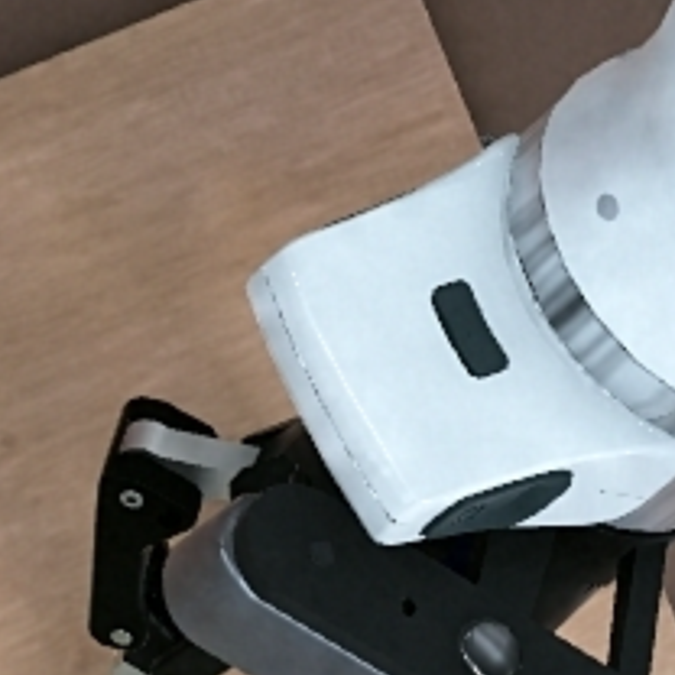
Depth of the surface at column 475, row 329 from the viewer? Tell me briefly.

0.96 m, roughly.

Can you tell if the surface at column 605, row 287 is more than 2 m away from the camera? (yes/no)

no

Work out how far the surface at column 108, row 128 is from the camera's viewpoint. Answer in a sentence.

I'd estimate 1.21 m.

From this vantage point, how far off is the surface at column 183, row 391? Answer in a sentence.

It's roughly 1.21 m from the lens.

